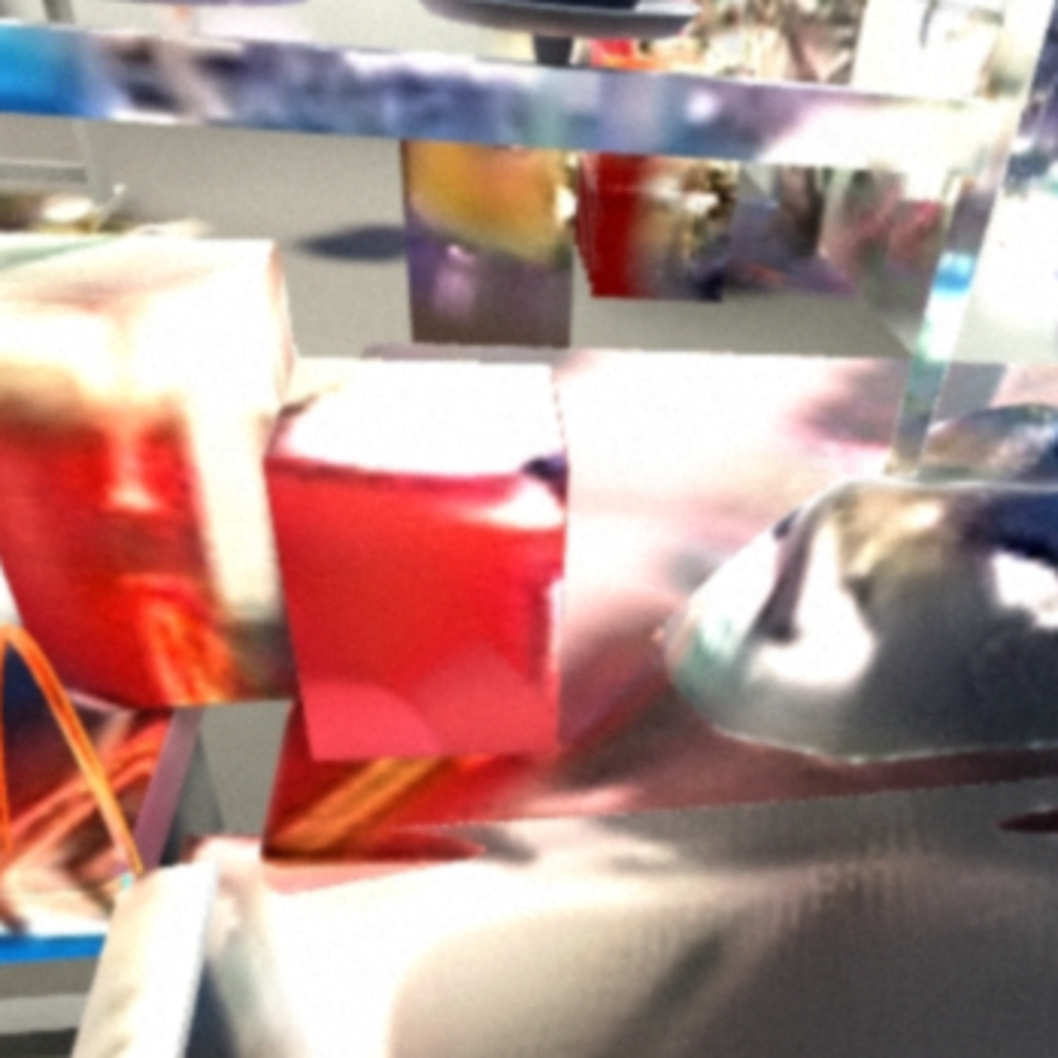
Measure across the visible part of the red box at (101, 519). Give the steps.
Physical size ≈ 21.7 cm
Edge pixels: (96, 236), (107, 827)
Size in the image = √((107 − 96)² + (827 − 236)²) = 591 px
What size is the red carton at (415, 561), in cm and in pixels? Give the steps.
Physical size ≈ 16.0 cm
Edge pixels: (415, 361), (415, 757)
Size in the image = 757 − 361 = 396 px
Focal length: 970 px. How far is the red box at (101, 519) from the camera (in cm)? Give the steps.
Distance = focal length × physical size / size in the image = 970 × 21.7 / 591 = 35.6 cm
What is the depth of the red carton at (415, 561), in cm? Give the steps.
Distance = focal length × physical size / size in the image = 970 × 16.0 / 396 = 39.2 cm
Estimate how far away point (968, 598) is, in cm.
40.8
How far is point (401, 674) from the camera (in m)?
0.384
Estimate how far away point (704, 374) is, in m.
0.776
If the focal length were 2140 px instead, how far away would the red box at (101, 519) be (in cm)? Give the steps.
Distance = focal length × physical size / size in the image = 2140 × 21.7 / 591 = 78.6 cm
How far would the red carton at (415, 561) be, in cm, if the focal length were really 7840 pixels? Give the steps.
Distance = focal length × physical size / size in the image = 7840 × 16.0 / 396 = 316.8 cm
